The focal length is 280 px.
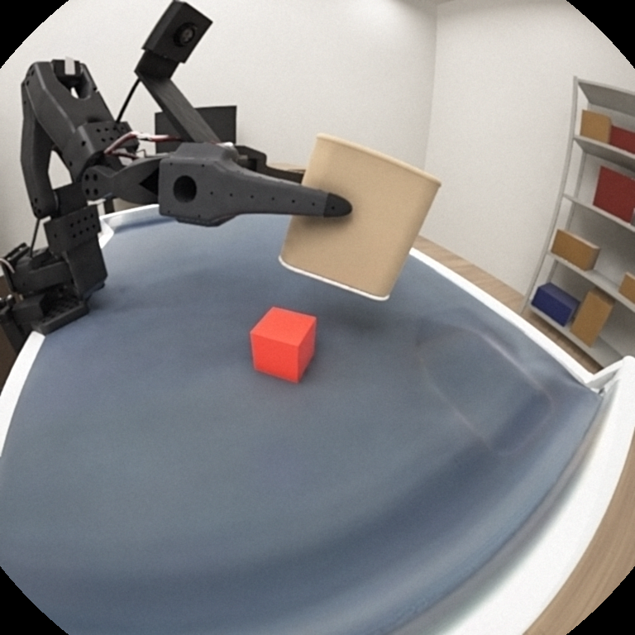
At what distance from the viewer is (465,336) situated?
21.5cm

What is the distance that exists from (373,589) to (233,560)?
0.056 metres

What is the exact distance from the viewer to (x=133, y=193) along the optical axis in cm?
12.8

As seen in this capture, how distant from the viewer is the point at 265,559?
0.081 m

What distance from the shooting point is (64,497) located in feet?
0.255

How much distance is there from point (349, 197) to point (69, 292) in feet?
0.916

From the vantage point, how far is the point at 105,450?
108 mm

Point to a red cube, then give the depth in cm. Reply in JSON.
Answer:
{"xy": [296, 334], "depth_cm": 15.7}

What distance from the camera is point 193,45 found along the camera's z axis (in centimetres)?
10.9

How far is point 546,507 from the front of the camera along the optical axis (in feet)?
0.239

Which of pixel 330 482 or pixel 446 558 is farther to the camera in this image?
pixel 330 482

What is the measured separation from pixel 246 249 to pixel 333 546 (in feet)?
1.084

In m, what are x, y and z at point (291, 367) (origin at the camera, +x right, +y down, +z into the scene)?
(-0.015, 0.029, 0.160)

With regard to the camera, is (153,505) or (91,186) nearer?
(153,505)

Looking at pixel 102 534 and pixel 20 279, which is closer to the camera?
pixel 102 534

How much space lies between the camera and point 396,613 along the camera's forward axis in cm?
5.7

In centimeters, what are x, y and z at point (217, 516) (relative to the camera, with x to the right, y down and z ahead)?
(-4.4, 8.7, 9.4)

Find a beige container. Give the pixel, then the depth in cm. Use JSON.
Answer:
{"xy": [337, 250], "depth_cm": 15.2}

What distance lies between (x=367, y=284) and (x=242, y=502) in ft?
0.437
